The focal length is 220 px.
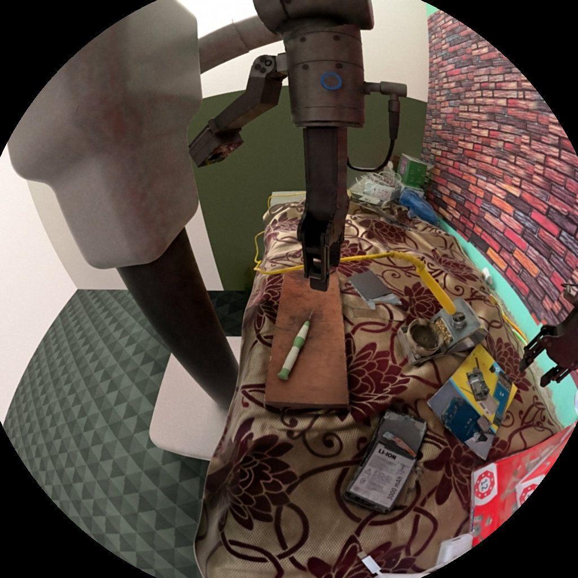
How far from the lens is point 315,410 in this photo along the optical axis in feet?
0.859

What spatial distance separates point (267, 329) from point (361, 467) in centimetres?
26.1

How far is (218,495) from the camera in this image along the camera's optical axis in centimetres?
19.7

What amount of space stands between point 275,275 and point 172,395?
0.579 m

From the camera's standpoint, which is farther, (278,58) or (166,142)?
(166,142)

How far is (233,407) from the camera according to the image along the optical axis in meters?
0.317

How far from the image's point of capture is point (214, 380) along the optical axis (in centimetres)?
46.6

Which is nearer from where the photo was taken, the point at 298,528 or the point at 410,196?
the point at 298,528

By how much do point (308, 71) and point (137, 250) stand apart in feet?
0.748

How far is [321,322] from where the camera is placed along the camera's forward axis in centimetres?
35.5

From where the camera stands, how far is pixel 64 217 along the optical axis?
15.3 cm

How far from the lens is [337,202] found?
0.157 metres

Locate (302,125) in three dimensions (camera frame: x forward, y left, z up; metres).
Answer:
(0.123, -0.009, 0.114)

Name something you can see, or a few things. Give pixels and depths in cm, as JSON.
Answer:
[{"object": "yellow soldering iron", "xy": [432, 286], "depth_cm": 23.6}, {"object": "opened phone", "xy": [395, 424], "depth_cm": 22.7}, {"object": "grey soldering iron stand", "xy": [469, 329], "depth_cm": 26.1}, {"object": "yellow booklet", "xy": [457, 389], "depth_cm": 24.7}, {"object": "green box", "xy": [411, 174], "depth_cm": 72.6}, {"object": "yellow cord", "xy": [400, 255], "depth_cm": 22.0}]

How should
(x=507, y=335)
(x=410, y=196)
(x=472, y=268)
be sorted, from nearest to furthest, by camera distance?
(x=507, y=335) < (x=472, y=268) < (x=410, y=196)

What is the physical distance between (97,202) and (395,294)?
506mm

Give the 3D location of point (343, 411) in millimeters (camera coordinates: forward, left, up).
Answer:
(252, -72, -162)

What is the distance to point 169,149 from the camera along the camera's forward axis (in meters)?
0.199
